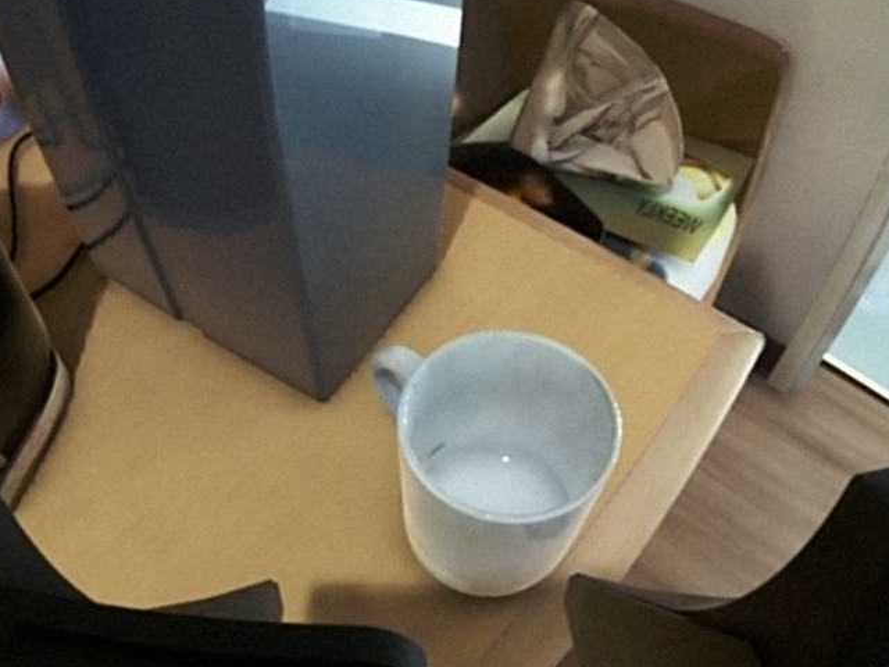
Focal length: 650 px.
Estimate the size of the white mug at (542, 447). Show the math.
True size ≈ 7.6 cm
Opposite edges: (401, 481), (620, 429)
Size in pixels = √((620 − 401)² + (481 − 429)²) = 225 px
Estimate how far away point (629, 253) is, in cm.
82.2
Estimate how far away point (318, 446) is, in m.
0.297
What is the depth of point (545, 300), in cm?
36.4
